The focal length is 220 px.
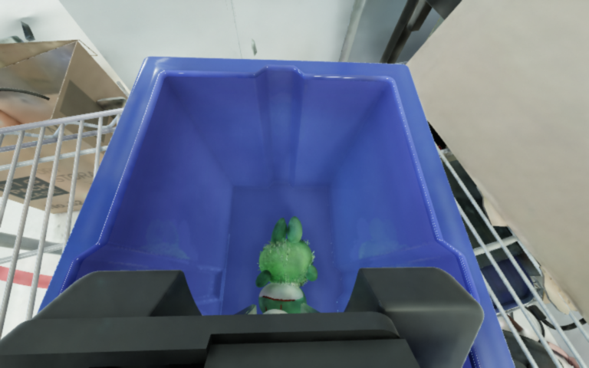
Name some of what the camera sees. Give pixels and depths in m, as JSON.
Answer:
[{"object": "green plush toy", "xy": [284, 273], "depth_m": 0.158}]

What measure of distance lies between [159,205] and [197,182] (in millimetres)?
39

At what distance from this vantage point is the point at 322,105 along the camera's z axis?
12.5 cm

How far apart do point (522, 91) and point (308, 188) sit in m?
0.23

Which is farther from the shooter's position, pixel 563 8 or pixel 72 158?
pixel 72 158

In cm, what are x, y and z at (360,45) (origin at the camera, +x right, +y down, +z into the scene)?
(29.5, -61.6, 96.6)

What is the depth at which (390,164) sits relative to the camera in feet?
0.35

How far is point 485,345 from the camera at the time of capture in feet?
0.21

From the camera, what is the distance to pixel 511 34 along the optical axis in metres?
0.21

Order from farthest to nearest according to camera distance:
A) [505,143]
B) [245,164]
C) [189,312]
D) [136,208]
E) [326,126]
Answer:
[505,143], [245,164], [326,126], [136,208], [189,312]

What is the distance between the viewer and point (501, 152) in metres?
0.22

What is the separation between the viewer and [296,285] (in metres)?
0.16

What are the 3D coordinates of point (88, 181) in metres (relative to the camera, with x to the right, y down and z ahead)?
(-0.719, -0.009, 0.758)

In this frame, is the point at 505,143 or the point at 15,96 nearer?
the point at 505,143

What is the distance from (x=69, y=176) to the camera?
2.351 ft

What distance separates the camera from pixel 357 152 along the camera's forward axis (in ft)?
0.49

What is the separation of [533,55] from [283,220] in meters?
0.28

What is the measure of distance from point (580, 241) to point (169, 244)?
0.32 m
